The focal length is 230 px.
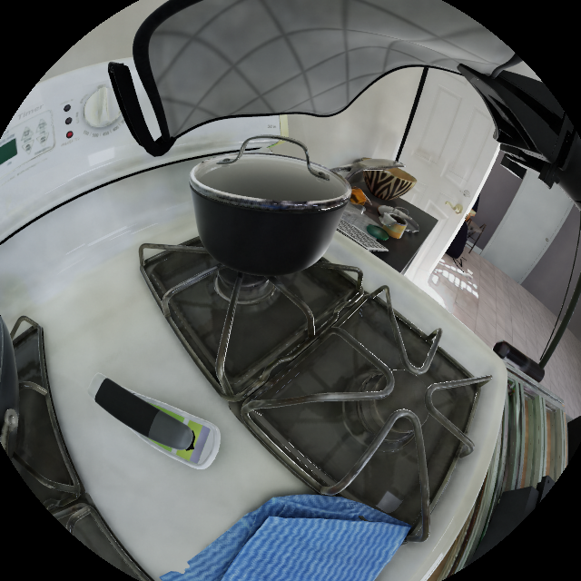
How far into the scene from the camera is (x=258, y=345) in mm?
237

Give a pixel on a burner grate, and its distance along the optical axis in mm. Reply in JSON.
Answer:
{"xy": [39, 335], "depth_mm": 148}

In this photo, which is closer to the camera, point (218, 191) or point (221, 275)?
point (218, 191)

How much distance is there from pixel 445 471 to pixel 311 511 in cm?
14.2

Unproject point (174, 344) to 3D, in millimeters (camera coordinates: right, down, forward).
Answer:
(-116, 54, 201)

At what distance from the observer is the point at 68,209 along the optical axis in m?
0.182

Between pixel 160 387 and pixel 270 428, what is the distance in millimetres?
106

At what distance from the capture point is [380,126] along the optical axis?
94.4 centimetres

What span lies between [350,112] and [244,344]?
1.007 metres

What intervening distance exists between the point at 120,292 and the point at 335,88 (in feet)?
1.036

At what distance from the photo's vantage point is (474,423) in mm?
170

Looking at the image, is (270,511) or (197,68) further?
(270,511)

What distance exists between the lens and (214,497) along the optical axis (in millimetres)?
115

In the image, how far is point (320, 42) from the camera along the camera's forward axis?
7.3 centimetres

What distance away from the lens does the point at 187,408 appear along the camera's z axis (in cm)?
16.3

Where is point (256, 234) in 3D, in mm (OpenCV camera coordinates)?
(-27, -45, 176)

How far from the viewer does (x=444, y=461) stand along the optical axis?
146 millimetres

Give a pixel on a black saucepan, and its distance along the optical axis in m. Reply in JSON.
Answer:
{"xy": [251, 234], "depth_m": 0.176}

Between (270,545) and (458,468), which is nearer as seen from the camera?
(270,545)
